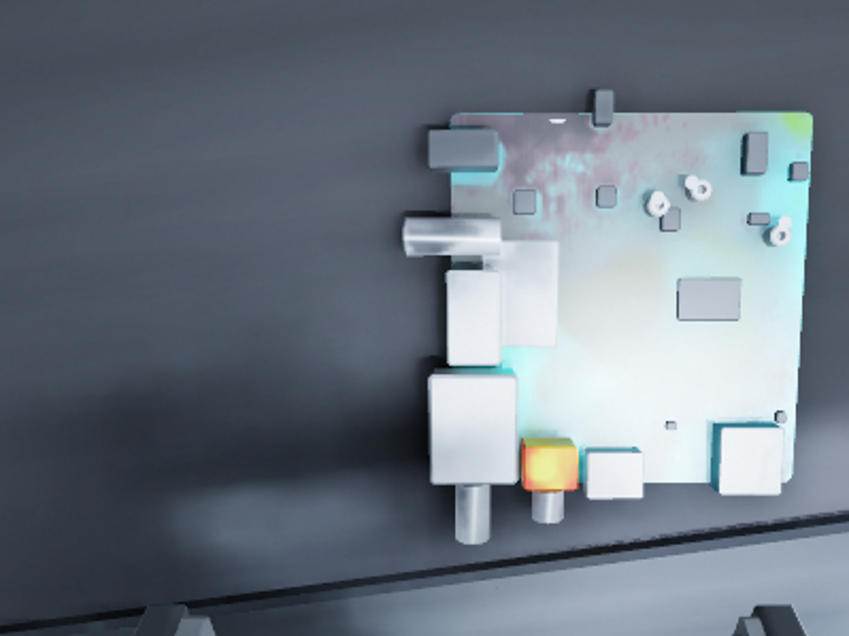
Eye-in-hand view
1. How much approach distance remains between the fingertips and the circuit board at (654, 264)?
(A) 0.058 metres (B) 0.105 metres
(B) 0.105 metres
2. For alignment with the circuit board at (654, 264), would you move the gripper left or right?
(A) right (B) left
(A) right
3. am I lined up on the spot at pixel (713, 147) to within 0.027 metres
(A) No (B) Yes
(A) No
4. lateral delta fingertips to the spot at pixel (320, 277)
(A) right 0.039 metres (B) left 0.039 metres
(B) left 0.039 metres
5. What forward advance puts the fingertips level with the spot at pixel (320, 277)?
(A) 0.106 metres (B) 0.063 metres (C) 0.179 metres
(A) 0.106 metres
